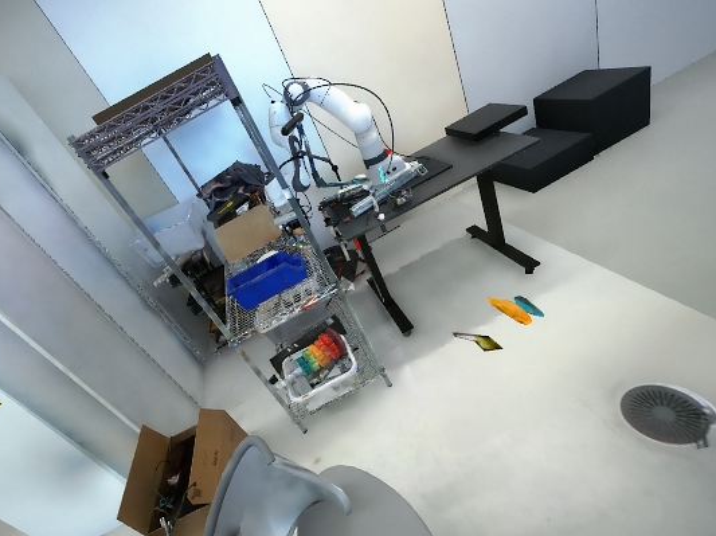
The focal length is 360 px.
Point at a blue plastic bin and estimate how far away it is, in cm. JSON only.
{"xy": [286, 276], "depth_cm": 161.2}
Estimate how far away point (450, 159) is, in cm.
190.1
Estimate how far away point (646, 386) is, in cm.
136.1
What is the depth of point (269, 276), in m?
1.587
